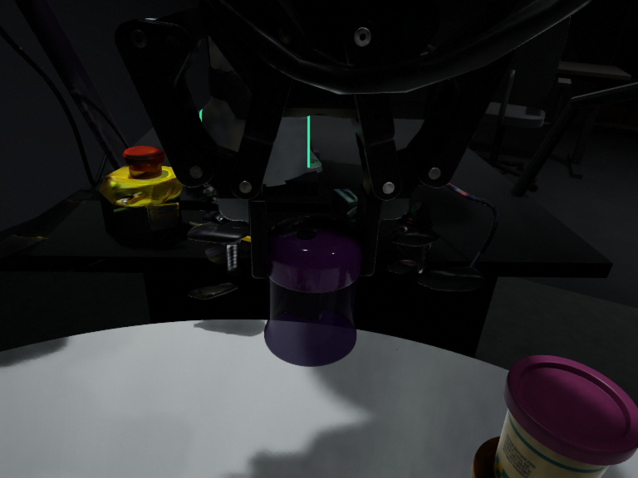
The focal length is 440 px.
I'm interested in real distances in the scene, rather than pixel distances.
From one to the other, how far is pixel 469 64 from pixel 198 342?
409 mm

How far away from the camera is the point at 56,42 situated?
494 mm

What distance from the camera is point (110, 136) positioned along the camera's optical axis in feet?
1.792

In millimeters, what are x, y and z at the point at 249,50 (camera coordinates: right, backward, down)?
(-24, -152, -65)

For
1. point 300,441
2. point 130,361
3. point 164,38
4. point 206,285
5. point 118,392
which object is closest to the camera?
point 164,38

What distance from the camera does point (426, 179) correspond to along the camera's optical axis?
0.580ft

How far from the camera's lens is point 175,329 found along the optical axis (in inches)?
17.94

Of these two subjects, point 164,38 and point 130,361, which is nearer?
point 164,38

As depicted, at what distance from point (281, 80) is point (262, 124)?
0.054 feet

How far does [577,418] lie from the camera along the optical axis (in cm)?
17.6

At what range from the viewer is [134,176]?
0.466 m

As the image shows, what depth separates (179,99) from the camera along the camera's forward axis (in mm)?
158

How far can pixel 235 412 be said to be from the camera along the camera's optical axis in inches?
14.50

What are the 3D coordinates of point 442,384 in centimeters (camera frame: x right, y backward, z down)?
(11.4, -40.8, 13.5)

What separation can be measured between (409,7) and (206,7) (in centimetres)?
6.8

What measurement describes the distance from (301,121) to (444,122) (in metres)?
0.436

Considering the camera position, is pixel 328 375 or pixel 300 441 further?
pixel 328 375

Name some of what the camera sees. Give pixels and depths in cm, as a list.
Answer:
- dark cable [485,243]: 44.9 cm
- stop button [134,190]: 45.6 cm
- purple container [292,332]: 19.8 cm
